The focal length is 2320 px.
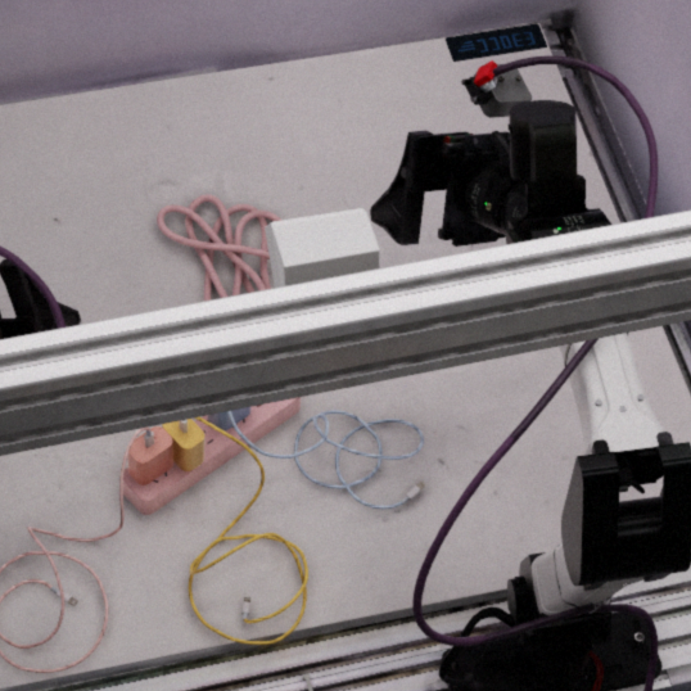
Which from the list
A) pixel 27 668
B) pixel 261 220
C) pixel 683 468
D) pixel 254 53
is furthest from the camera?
pixel 254 53

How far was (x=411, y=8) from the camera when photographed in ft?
8.677

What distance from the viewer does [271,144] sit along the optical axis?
253.6 cm

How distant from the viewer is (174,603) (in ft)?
7.243

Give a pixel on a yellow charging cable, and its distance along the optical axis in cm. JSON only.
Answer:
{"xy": [245, 604], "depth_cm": 220.4}

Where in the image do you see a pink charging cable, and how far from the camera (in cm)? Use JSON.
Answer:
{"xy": [71, 599], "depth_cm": 220.0}

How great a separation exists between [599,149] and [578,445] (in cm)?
40.4

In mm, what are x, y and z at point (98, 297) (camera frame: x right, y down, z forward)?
(-257, -50, 2407)

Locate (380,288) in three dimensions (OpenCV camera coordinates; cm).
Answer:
(1.8, -2.9, 116.6)

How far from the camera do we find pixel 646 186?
2598 millimetres

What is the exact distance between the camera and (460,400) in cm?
235.7

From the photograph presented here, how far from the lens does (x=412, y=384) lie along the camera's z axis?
236.5cm

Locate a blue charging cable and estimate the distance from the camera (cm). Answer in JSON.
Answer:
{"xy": [418, 488], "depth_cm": 227.8}

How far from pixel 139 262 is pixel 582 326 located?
4.164ft

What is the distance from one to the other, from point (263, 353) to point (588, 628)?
102.8 centimetres

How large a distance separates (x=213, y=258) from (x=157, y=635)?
448mm

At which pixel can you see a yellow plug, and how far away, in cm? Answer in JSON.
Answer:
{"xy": [190, 447], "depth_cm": 222.6}

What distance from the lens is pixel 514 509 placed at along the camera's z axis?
7.503 ft

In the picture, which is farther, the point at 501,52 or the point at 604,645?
the point at 501,52

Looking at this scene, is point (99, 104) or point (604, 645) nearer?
point (604, 645)

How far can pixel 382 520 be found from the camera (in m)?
2.272
